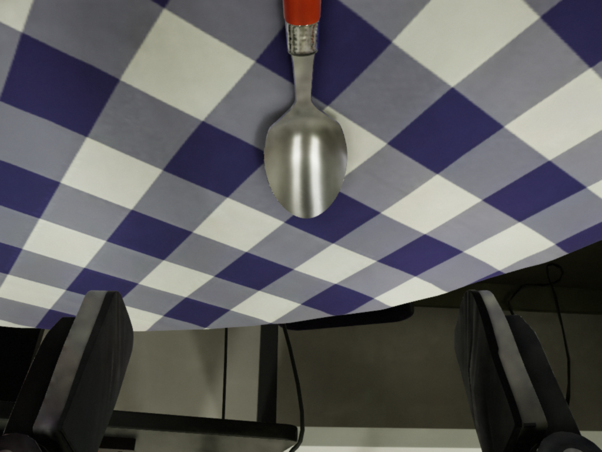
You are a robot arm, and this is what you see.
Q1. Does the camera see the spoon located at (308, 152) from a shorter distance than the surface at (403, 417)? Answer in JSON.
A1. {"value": true}

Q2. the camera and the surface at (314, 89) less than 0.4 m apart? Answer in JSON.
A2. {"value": true}

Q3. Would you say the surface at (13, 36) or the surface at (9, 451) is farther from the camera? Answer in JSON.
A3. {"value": "surface at (13, 36)"}

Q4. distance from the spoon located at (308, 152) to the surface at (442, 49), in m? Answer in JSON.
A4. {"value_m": 0.080}

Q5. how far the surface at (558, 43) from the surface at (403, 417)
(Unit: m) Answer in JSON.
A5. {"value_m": 1.591}

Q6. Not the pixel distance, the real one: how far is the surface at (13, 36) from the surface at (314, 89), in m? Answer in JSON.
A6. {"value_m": 0.126}

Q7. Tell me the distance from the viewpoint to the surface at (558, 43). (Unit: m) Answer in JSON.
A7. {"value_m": 0.212}

